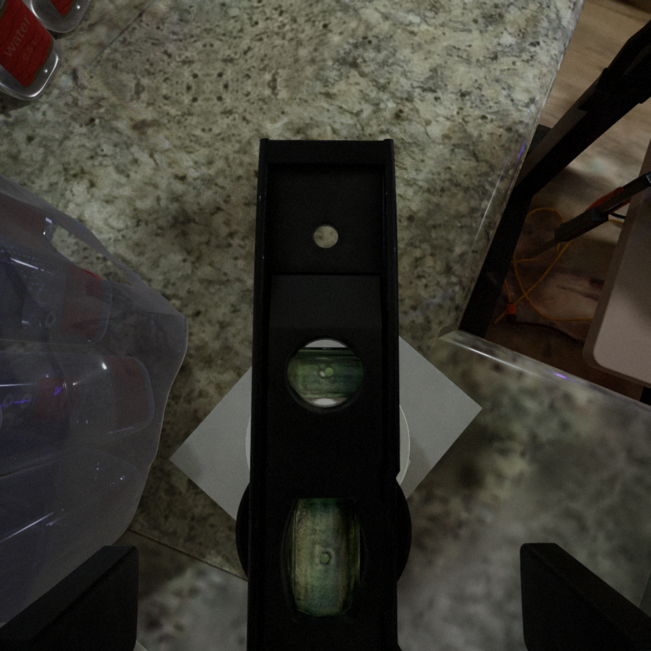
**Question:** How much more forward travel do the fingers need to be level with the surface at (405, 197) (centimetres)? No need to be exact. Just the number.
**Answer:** 26

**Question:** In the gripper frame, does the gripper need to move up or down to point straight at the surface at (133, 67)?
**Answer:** up

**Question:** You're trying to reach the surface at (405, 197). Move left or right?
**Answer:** right

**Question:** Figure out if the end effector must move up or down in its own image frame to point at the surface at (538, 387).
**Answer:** up

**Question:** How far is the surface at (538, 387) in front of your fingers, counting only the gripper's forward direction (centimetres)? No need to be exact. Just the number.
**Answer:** 26

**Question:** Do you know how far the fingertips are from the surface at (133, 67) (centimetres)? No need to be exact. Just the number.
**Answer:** 44

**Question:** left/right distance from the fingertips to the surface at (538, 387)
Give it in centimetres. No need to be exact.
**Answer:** right: 17

